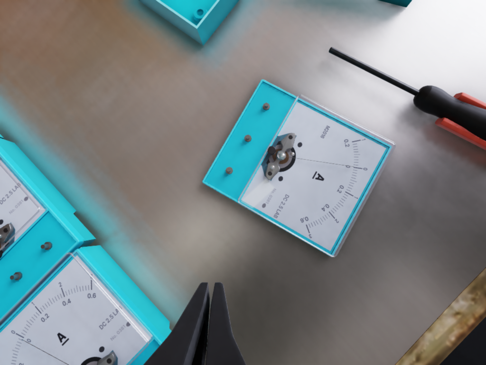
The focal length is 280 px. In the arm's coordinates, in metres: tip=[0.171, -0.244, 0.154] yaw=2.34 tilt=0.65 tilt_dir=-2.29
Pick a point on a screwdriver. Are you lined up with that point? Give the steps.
Screwdriver: pixel (471, 112)
Going straight down, the gripper lands at: (232, 259)
Error right in the picture ≈ 0.167 m
Error up in the picture ≈ 0.104 m
Picture right, in the arm's axes = (cos(yaw), sin(yaw)) = (cos(2.34), sin(2.34)) = (-0.696, 0.718)
Picture up, in the arm's axes = (-sin(yaw), cos(yaw)) = (-0.718, -0.696)
Move = error right × picture right + error up × picture up = 0.167 × (-0.696, 0.718) + 0.104 × (-0.718, -0.696) = (-0.191, 0.048) m
Goal = tip + move = (0.171, -0.244) + (-0.191, 0.048) = (-0.020, -0.196) m
Length of the move = √((-0.191)² + 0.048²) = 0.197 m
Lined up (within 0.02 m)? 0.197 ≥ 0.02, so no
